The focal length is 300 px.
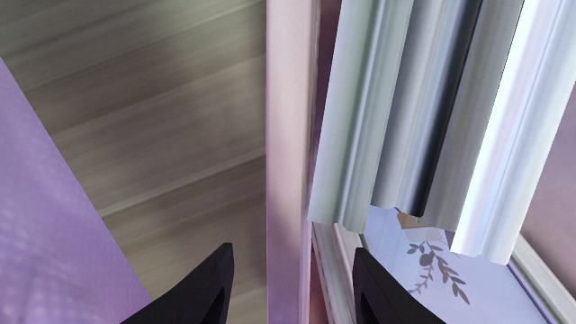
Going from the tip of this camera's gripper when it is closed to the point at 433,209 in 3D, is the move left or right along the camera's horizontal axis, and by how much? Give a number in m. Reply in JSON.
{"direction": "right", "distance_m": 0.056}

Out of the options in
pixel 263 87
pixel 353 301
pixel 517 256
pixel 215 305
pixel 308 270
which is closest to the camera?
pixel 215 305

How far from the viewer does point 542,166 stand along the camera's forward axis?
0.106 meters

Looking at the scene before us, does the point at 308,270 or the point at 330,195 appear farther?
the point at 308,270

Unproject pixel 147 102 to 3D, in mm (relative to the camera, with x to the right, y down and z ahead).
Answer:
(-125, -53, 262)

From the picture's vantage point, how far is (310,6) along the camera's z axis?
96 mm

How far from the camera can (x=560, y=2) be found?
0.094m

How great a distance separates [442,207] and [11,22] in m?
0.333

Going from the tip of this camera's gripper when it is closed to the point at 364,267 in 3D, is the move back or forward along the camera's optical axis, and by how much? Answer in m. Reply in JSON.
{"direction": "back", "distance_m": 0.017}

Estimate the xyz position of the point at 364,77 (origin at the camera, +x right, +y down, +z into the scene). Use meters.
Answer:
(0.025, -0.027, 0.096)

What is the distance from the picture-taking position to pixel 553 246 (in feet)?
0.678

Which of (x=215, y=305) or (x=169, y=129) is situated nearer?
(x=215, y=305)

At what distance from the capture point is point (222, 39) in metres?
0.256

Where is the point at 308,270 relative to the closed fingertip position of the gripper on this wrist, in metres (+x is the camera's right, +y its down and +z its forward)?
(0.009, 0.021, 0.045)

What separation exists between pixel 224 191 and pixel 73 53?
17.3 centimetres

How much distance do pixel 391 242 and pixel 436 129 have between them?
148mm

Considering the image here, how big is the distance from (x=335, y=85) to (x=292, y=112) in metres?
0.017

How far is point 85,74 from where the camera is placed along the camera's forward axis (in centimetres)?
25.1

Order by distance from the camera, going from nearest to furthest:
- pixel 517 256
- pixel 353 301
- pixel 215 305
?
pixel 215 305 → pixel 353 301 → pixel 517 256

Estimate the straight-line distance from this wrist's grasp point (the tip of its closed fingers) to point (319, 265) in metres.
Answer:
0.128

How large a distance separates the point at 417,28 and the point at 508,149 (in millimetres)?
56

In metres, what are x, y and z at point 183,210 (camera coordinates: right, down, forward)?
(-0.103, 0.047, 0.291)

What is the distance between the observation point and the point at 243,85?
26.7cm

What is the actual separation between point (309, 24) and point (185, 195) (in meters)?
0.232

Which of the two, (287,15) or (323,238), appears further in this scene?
(323,238)

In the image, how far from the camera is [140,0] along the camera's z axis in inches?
9.52

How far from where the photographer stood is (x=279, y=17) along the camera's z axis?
95 millimetres
